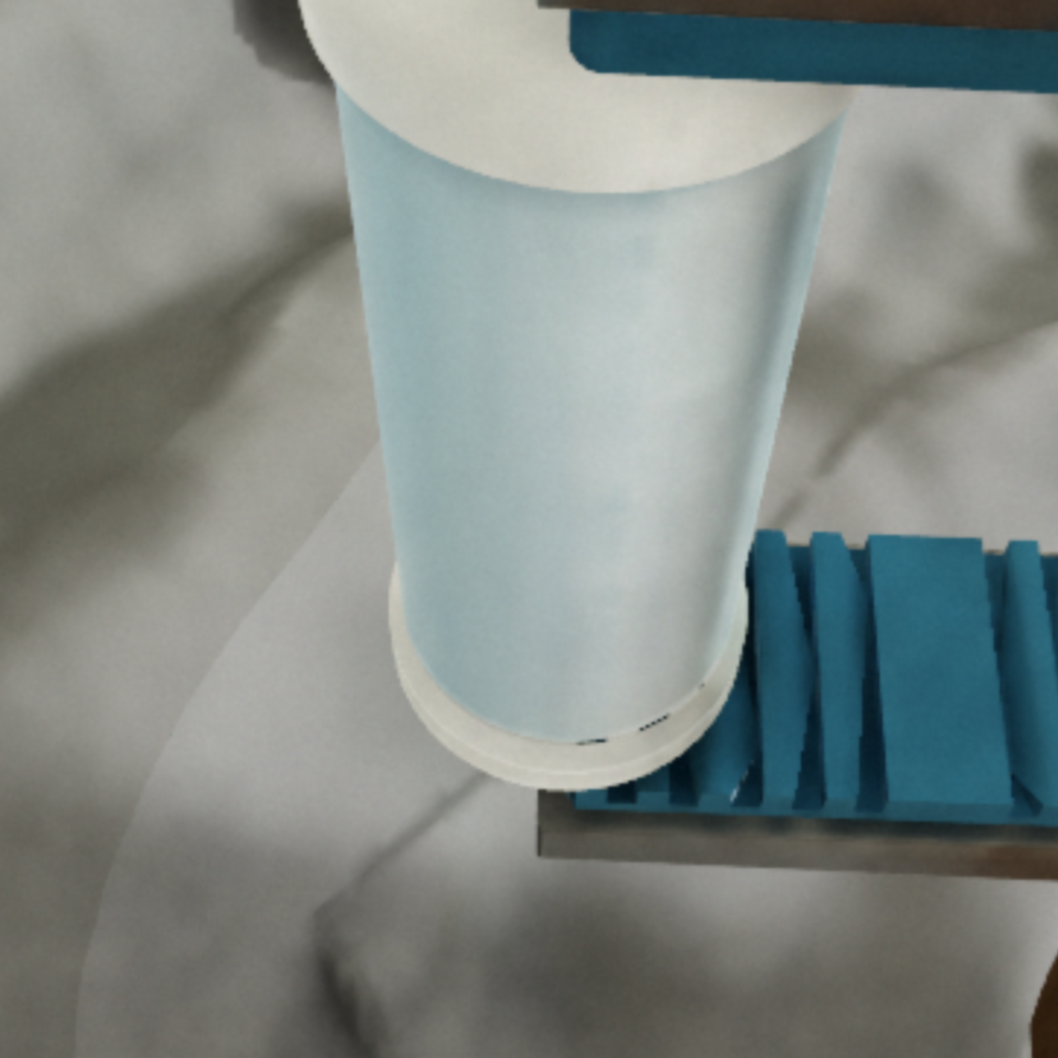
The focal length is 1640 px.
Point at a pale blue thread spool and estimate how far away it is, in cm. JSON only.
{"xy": [568, 320], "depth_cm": 6.5}
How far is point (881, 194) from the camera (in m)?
0.290
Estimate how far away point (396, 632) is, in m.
0.104
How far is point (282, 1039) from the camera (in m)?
0.181
